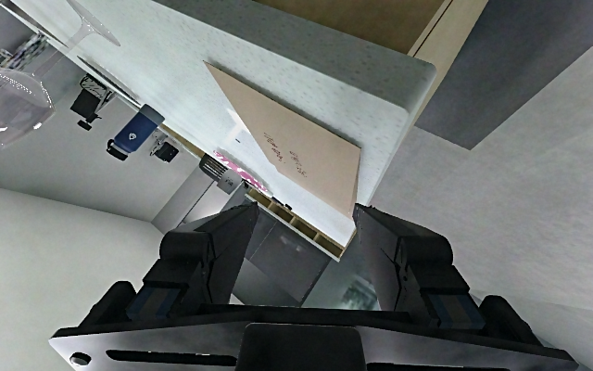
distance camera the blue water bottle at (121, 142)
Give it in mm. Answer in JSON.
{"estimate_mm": 919}

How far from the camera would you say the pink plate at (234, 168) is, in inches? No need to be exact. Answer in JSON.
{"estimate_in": 34}

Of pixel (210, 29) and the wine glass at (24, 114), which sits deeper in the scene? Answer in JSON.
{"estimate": "wine glass at (24, 114)"}

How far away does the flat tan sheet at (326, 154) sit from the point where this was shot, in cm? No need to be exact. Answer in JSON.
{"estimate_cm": 22}

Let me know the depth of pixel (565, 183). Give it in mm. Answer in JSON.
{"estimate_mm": 1177}

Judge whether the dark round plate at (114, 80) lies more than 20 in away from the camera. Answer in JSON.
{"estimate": true}

